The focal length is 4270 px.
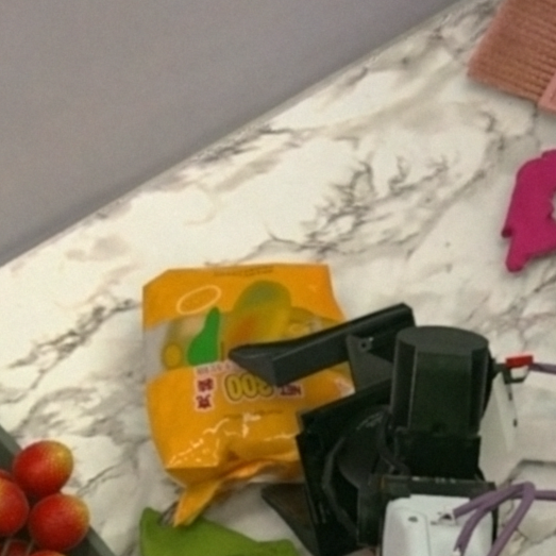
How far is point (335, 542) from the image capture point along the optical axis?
280.8 centimetres

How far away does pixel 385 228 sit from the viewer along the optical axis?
302.2cm

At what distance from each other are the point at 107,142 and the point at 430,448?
1.456ft

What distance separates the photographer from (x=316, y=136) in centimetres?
307.1

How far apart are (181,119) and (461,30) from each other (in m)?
0.241

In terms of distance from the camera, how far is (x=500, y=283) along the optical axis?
2.996 meters

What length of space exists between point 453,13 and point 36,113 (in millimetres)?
389

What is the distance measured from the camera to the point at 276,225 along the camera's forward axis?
3019mm

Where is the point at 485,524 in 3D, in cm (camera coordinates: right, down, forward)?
(12.5, 14.9, 257.2)

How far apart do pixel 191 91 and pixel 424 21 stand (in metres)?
0.229

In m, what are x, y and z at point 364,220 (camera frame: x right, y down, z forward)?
(0.061, -0.041, 3.025)

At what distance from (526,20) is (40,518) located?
60.0 centimetres

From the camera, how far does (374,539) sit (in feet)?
8.615

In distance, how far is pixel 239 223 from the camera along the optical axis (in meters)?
3.019

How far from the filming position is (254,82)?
3062 millimetres

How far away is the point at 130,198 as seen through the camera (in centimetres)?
302.8

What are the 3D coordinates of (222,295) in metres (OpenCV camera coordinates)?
(-0.038, 0.012, 2.898)
